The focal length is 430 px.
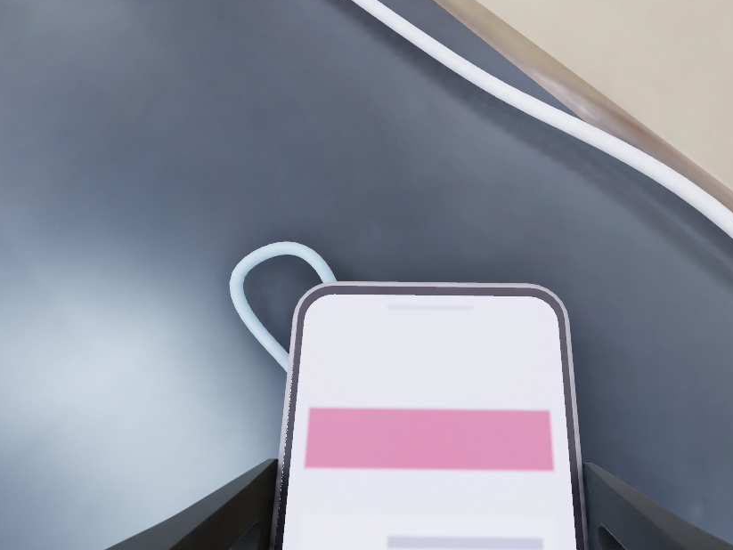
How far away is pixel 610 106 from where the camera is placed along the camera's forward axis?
19.5cm

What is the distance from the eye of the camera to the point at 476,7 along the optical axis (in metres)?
0.229

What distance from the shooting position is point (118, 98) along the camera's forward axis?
0.232m

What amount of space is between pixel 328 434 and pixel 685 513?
0.126 metres

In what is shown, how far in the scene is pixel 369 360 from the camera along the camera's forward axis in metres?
0.112

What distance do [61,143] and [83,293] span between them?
0.252ft

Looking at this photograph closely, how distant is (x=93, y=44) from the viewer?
0.248 metres

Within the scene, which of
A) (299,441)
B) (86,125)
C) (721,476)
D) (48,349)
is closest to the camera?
(299,441)

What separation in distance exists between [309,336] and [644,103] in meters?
0.175

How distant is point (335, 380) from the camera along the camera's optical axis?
0.364 feet

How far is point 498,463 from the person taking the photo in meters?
0.097

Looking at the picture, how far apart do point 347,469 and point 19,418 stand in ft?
0.472

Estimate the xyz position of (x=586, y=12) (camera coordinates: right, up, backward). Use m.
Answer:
(0.094, 0.108, -0.183)

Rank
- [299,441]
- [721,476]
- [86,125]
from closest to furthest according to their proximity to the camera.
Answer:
[299,441] < [721,476] < [86,125]

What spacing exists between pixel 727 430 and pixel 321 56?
235 millimetres

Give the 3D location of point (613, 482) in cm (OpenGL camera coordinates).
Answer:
(5.4, -4.5, -8.3)

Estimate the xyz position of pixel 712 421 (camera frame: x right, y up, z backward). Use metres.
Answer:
(0.125, -0.053, -0.135)

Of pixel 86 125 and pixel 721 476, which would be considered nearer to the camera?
pixel 721 476

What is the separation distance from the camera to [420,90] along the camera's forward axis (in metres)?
0.210

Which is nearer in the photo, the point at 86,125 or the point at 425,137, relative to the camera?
the point at 425,137

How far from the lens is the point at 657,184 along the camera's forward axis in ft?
0.570

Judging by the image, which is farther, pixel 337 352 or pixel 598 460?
pixel 598 460

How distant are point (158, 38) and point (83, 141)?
6.4 cm
